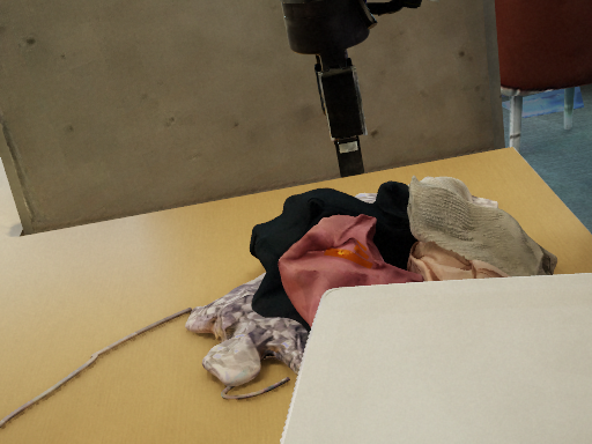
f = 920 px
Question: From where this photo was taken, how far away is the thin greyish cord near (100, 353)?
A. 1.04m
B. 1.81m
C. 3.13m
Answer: A. 1.04m

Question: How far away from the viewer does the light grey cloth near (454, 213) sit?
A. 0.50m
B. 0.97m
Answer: B. 0.97m

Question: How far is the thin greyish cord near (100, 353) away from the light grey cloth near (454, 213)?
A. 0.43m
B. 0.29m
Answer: A. 0.43m

